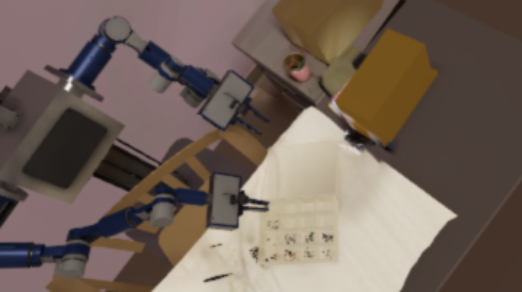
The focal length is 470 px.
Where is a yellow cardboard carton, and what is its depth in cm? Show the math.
Position in the image: (396, 90)
Edge pixels: (356, 130), (418, 40)
Span in the image = √((418 − 356)² + (130 − 40)²) = 109 px
Real span ≈ 32.9 cm
Depth = focal length × real span ÷ span in the image = 470 × 32.9 ÷ 109 = 141.9 cm
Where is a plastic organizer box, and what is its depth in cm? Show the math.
Position in the image: (307, 196)
Edge pixels: (297, 144), (297, 264)
Span in the image = 264 − 144 = 120 px
Real span ≈ 39.4 cm
Depth = focal length × real span ÷ span in the image = 470 × 39.4 ÷ 120 = 154.3 cm
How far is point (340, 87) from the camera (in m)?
1.62
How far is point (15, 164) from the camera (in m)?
1.25
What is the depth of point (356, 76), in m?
1.38
